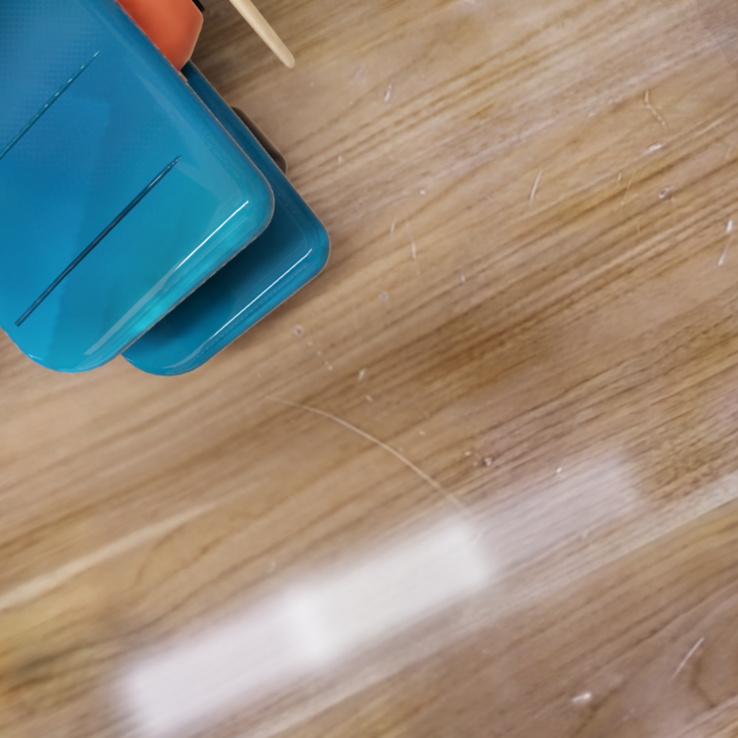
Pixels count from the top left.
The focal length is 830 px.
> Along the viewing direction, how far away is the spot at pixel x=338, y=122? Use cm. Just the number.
42.0
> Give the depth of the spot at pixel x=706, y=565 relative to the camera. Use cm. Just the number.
38.7
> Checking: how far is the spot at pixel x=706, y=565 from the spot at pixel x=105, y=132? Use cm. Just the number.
32.0
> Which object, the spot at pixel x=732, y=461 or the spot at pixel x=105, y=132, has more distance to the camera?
spot at pixel x=732, y=461
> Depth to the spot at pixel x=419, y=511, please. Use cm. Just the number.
39.4
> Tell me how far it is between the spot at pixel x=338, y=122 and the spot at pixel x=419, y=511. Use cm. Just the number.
20.0
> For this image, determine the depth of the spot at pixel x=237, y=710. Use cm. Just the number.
38.4
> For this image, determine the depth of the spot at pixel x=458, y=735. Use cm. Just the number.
38.0
